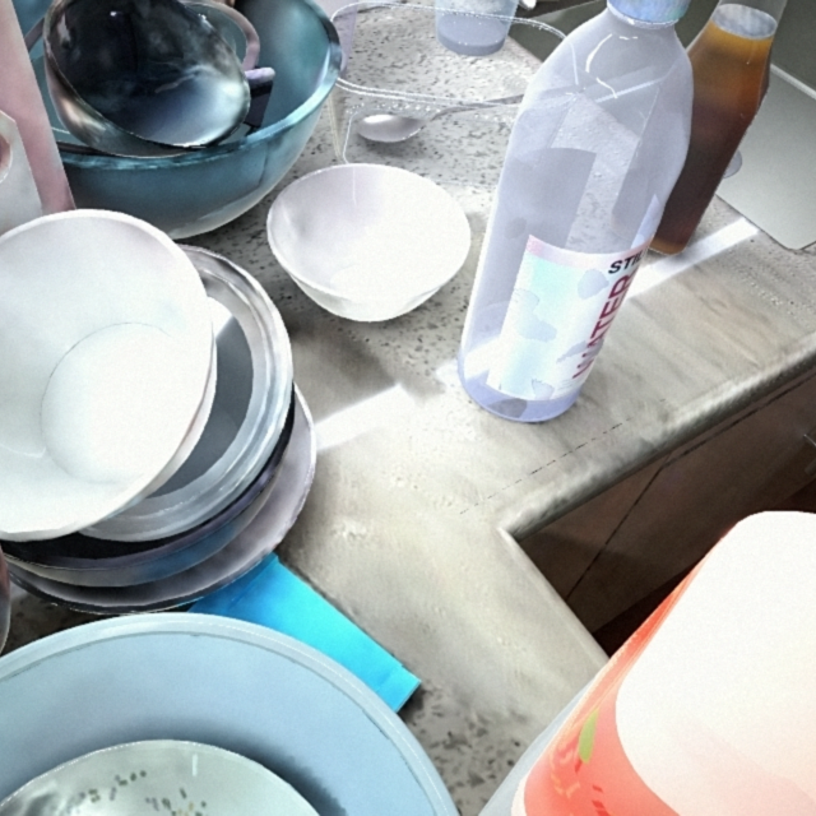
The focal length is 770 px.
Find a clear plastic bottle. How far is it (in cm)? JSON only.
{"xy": [619, 82], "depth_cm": 31.4}
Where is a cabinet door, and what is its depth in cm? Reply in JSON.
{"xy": [624, 566], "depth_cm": 87.0}
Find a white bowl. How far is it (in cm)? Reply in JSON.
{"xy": [100, 334], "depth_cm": 39.6}
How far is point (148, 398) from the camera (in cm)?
37.9
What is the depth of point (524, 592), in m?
0.413
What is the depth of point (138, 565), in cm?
32.8
